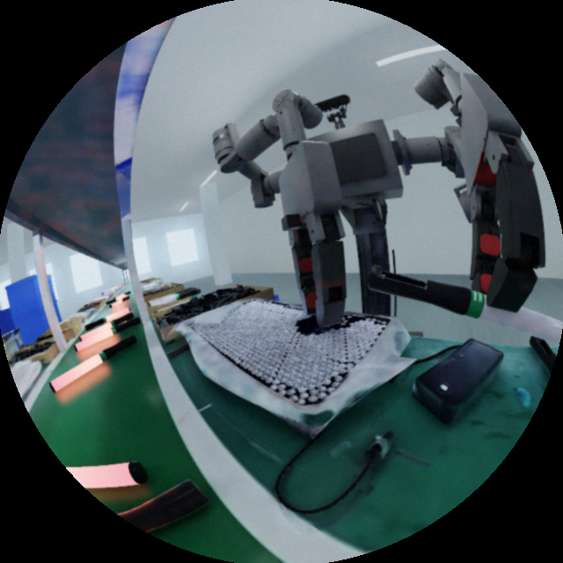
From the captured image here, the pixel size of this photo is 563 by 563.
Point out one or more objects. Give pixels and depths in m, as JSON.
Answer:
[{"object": "battery container", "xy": [241, 383], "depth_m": 0.224}, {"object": "light wand", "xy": [406, 288], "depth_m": 0.184}, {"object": "black power bank", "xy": [457, 379], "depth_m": 0.142}]

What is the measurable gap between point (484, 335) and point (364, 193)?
1.816 m

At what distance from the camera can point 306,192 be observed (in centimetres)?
26.1

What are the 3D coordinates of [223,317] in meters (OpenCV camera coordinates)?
(-0.148, 0.090, 0.478)

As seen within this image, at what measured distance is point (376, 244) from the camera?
2.589 ft

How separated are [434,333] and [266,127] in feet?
6.461

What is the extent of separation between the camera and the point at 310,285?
1.300ft

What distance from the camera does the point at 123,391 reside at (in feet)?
0.829

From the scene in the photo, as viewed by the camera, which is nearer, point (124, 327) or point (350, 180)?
point (350, 180)

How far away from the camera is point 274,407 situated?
17.9 centimetres

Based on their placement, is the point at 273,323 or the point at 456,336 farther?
the point at 456,336

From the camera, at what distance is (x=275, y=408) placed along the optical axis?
0.177m

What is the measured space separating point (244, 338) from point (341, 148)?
605mm

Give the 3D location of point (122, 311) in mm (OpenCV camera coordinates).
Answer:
(-933, 178, 883)

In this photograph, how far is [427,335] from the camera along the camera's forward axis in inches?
55.47

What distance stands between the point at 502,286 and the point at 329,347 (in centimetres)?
23.7

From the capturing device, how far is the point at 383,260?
791mm

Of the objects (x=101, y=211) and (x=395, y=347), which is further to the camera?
(x=101, y=211)
